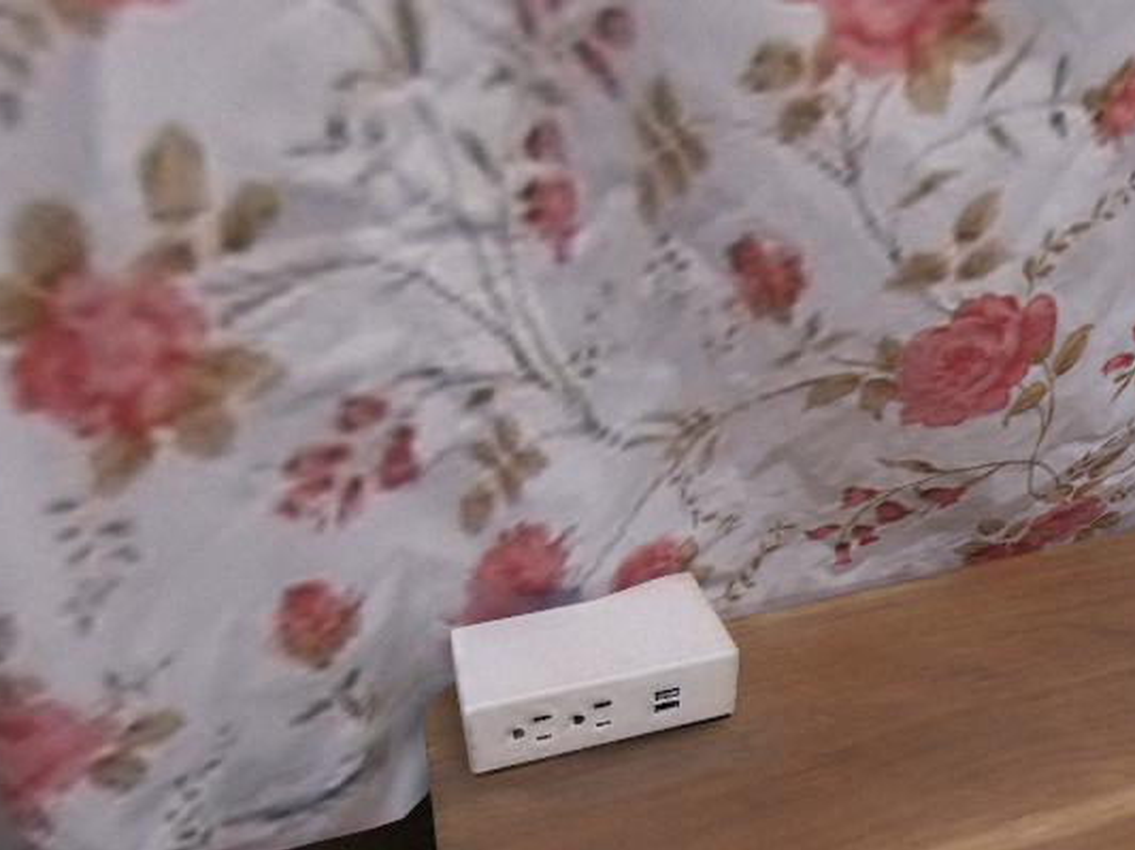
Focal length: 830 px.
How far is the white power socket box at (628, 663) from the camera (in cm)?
41.2
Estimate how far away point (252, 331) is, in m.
0.300
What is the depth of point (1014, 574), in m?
0.542
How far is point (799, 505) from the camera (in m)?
0.476
